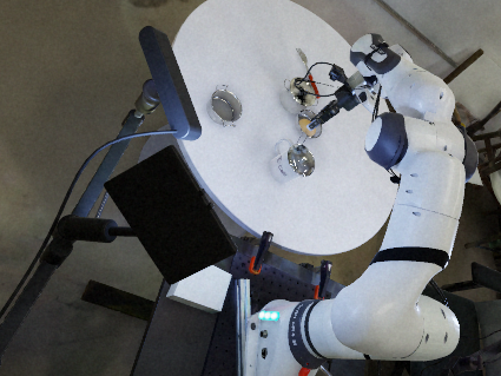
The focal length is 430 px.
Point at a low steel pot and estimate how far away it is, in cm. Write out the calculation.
Position in the image: (225, 106)
Edge pixels: (208, 99), (240, 115)
Apparent size = √((240 − 208)² + (115 − 99)²) = 36 px
Actual size ≈ 9.8 cm
Depth = focal length × actual size ÷ apparent size = 430 × 9.8 ÷ 36 = 117.1 cm
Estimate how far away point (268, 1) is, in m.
1.478
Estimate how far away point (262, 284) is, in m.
1.036
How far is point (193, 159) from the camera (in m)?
1.101
